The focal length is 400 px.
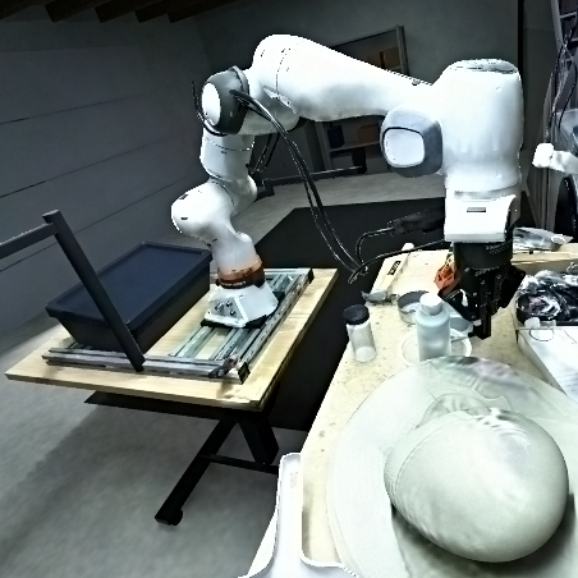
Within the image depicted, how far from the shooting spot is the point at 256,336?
3.618ft

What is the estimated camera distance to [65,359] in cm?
128.0

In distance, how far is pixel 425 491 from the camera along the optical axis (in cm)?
40.4

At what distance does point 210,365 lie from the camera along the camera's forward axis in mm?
1051

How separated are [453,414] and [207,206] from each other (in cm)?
72.1

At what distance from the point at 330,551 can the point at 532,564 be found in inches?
9.05

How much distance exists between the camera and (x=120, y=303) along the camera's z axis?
1239 mm

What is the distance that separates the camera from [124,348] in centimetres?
110.0

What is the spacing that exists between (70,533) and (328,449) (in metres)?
1.643

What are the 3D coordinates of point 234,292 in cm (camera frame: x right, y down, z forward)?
(-12.1, 0.2, 111.9)

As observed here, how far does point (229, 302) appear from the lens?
1136 mm

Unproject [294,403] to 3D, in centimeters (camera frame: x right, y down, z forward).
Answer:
(7.9, 56.7, 203.2)

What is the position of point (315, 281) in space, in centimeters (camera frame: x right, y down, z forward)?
(12.2, -3.2, 135.2)

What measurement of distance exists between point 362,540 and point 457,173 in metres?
0.447

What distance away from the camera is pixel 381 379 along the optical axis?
0.710 metres

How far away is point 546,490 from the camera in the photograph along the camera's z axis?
0.339m
